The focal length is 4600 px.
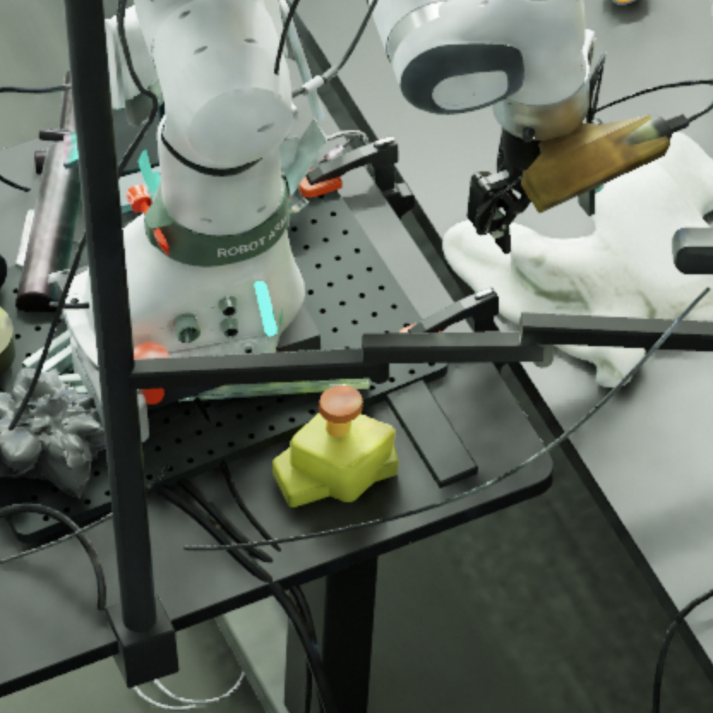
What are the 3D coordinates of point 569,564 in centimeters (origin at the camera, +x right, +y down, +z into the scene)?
(23.8, 23.2, 514.0)

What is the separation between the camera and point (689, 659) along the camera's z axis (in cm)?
504.9

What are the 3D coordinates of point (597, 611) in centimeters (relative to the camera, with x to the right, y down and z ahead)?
(26.6, 28.2, 509.7)

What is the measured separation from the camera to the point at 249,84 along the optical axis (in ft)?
12.962

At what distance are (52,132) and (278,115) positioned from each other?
557mm

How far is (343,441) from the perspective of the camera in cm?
418.7

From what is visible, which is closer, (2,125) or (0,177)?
(0,177)

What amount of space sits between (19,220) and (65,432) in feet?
1.059

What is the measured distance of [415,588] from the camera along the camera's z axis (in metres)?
5.127

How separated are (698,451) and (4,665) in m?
0.689

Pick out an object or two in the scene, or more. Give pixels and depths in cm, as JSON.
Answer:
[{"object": "yellow block", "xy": [340, 463], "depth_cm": 416.8}]

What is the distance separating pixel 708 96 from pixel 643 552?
58.3 centimetres

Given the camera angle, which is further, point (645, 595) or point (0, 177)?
point (645, 595)

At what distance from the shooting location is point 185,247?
4.176 meters

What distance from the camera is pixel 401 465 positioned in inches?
166.99

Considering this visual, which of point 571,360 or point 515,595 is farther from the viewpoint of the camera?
point 515,595

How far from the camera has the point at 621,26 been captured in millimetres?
4665

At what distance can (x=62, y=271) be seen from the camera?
168.85 inches
